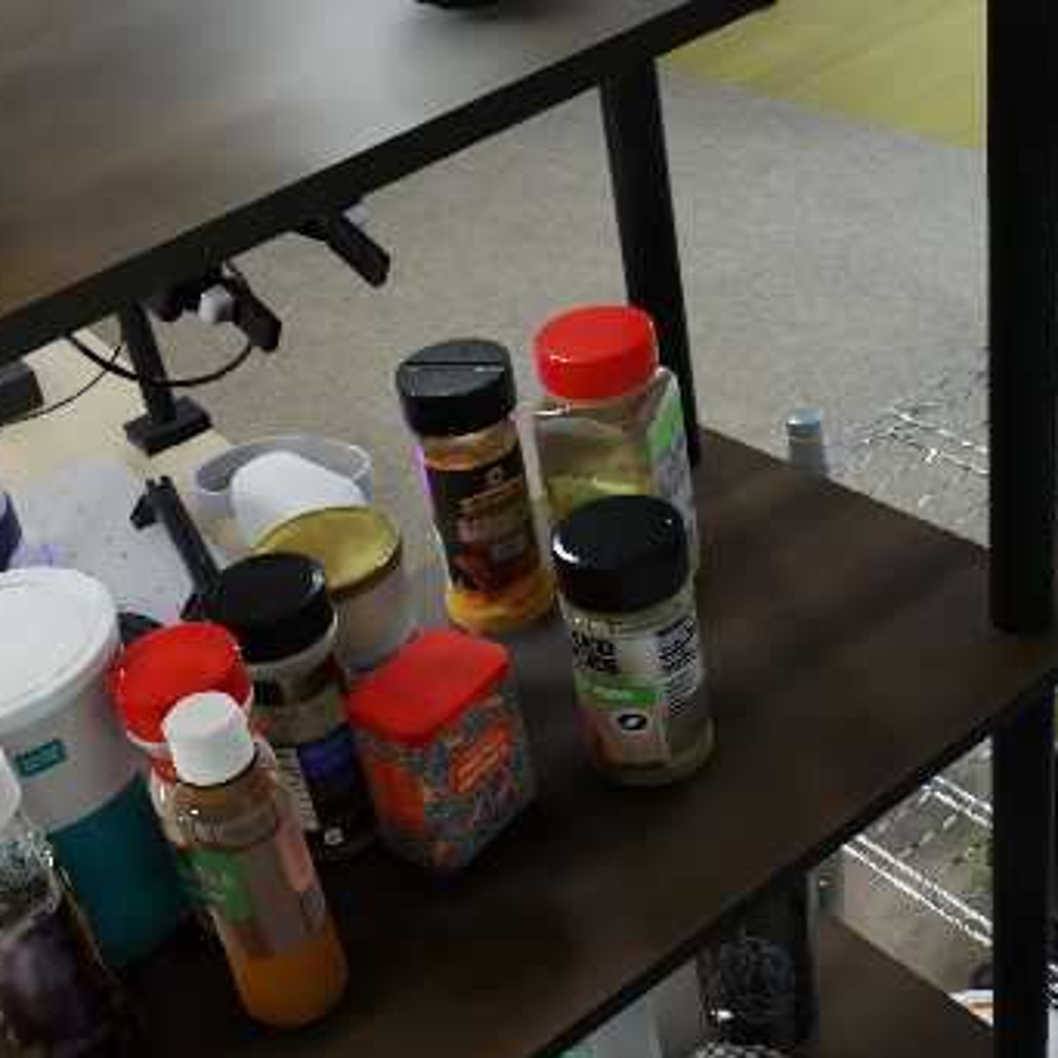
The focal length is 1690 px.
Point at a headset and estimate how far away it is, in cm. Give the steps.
Pixel: (279, 471)
Edges: (201, 512), (364, 452)
Apparent size = √((364 − 201)² + (512 − 452)²) = 174 px
True size ≈ 17.6 cm
Depth = focal length × true size / apparent size = 1690 × 17.6 / 174 = 170.9 cm
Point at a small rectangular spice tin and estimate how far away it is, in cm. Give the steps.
Pixel: (477, 781)
Edges: (374, 805), (528, 761)
Apparent size = √((528 − 374)² + (805 − 761)²) = 160 px
True size ≈ 6.9 cm
Depth = focal length × true size / apparent size = 1690 × 6.9 / 160 = 72.9 cm
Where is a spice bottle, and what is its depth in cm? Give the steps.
Pixel: (626, 719)
Edges: (578, 693), (701, 673)
Apparent size = √((701 − 578)² + (693 − 673)²) = 125 px
True size ≈ 5.2 cm
Depth = focal length × true size / apparent size = 1690 × 5.2 / 125 = 70.3 cm
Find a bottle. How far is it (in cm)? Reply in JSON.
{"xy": [88, 1028], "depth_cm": 64.4}
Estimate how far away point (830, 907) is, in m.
1.318
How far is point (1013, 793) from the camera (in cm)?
81.5
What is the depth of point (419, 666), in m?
0.704
